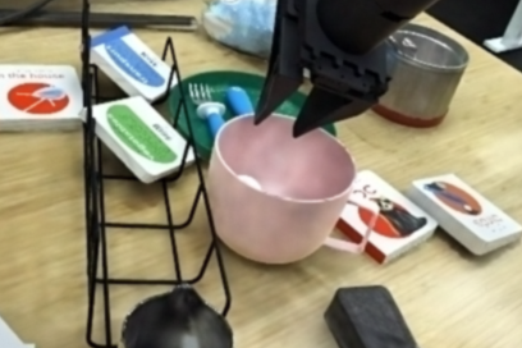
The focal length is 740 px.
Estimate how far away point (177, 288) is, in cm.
48.7
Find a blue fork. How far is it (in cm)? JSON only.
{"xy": [215, 113], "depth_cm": 78.9}
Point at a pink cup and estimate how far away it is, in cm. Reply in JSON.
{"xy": [301, 187], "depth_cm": 71.4}
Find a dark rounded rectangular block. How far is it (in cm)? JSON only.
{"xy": [348, 319], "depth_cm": 58.2}
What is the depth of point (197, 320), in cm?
49.3
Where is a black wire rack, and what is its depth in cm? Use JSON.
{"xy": [94, 187], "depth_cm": 50.7}
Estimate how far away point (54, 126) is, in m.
0.728
